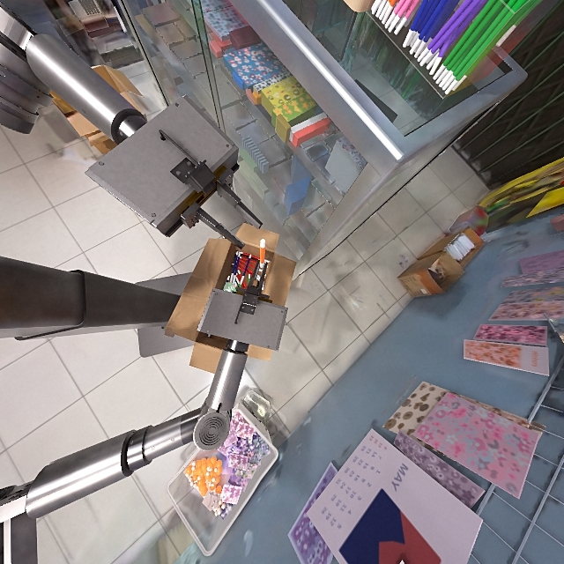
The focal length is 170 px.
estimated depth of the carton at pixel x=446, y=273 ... 133.2 cm
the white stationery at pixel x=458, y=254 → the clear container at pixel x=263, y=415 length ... 181.7 cm
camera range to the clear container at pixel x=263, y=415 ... 111.9 cm
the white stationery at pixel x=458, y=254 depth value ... 130.7 cm
